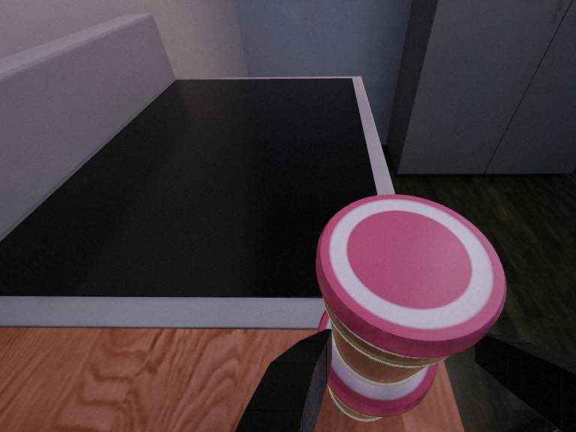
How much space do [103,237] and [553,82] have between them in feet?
6.70

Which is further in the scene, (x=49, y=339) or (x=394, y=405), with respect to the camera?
(x=49, y=339)

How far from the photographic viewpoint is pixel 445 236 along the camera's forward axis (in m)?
0.12

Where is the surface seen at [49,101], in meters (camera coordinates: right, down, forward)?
(-0.385, -0.188, 0.496)

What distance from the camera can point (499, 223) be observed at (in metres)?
1.48

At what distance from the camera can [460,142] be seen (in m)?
1.60

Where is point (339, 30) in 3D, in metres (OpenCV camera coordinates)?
(0.335, -1.166, 1.680)

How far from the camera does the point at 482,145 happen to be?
1601 mm

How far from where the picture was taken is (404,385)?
159 millimetres

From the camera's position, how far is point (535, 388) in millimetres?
97

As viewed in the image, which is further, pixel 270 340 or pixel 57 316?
pixel 57 316

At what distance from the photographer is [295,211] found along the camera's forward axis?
1.331 ft

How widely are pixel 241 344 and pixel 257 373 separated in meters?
0.03

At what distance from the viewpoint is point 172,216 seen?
422 mm

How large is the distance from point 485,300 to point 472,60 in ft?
5.56

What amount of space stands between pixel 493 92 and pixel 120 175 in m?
1.78
